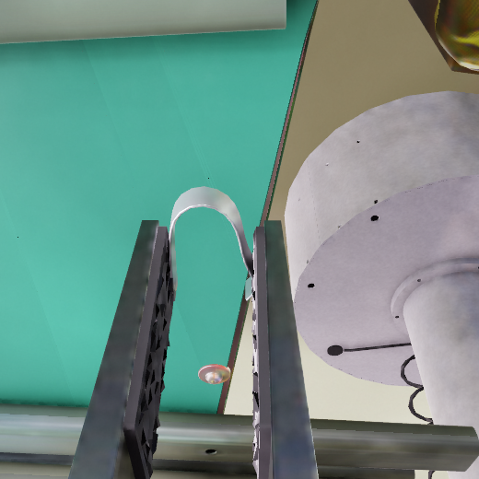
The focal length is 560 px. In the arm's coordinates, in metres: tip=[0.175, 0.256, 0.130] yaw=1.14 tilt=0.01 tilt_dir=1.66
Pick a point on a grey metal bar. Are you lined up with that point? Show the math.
Grey metal bar: at (441, 450)
Spot straight below the gripper: (218, 139)
Error right in the picture ≈ 0.110 m
Error up in the picture ≈ -0.181 m
Picture right, in the arm's axes = (cos(yaw), sin(yaw)) = (cos(1.14), sin(1.14)) = (0.418, 0.909)
Picture up, in the arm's axes = (-sin(yaw), cos(yaw)) = (-0.909, 0.418)
Move = error right × picture right + error up × picture up = 0.110 × (0.418, 0.909) + (-0.181) × (-0.909, 0.418) = (0.211, 0.024) m
Target = tip + move = (0.175, 0.256) + (0.211, 0.024) = (0.386, 0.280) m
Length of the move = √(0.211² + 0.024²) = 0.212 m
Lined up (within 0.02 m)? 0.212 ≥ 0.02, so no
